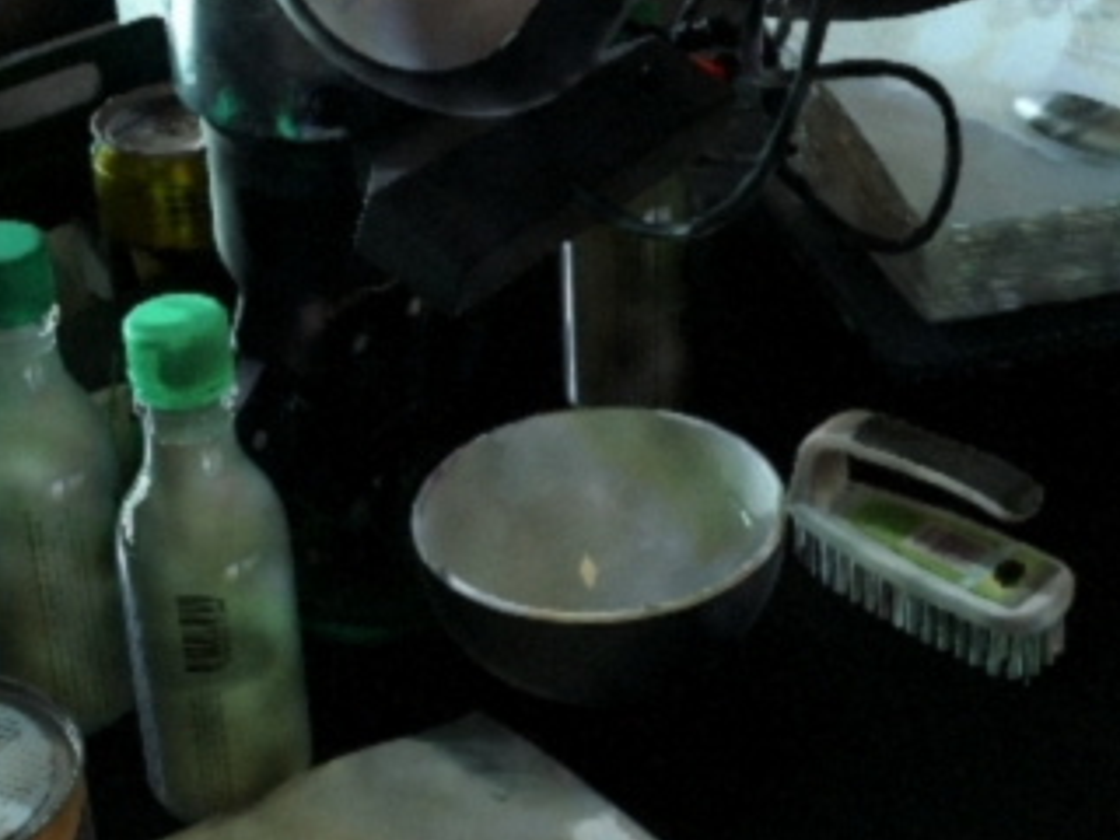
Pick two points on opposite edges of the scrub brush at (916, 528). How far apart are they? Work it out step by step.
Physical size ≈ 10.4 cm
Edge pixels: (795, 471), (1070, 602)
Apparent size = √((1070 − 795)² + (602 − 471)²) = 305 px
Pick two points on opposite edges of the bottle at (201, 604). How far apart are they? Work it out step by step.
Physical size ≈ 4.7 cm
Edge pixels: (126, 616), (296, 591)
Apparent size = √((296 − 126)² + (616 − 591)²) = 172 px
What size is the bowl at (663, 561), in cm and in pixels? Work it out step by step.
Physical size ≈ 11.0 cm
Edge pixels: (416, 560), (784, 560)
Apparent size = 784 − 416 = 368 px
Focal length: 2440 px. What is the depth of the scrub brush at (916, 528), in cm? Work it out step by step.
Distance = focal length × physical size / apparent size = 2440 × 10.4 / 305 = 83.2 cm
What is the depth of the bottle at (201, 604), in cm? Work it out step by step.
Distance = focal length × physical size / apparent size = 2440 × 4.7 / 172 = 66.7 cm
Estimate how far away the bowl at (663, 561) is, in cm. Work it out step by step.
Distance = focal length × physical size / apparent size = 2440 × 11.0 / 368 = 72.9 cm
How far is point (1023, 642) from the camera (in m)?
0.800
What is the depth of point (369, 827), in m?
0.705
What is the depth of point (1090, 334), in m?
0.907
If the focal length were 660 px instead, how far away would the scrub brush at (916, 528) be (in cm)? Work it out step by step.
Distance = focal length × physical size / apparent size = 660 × 10.4 / 305 = 22.5 cm
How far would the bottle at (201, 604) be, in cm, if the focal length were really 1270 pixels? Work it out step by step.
Distance = focal length × physical size / apparent size = 1270 × 4.7 / 172 = 34.7 cm
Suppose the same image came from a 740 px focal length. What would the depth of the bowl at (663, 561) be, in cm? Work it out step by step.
Distance = focal length × physical size / apparent size = 740 × 11.0 / 368 = 22.1 cm
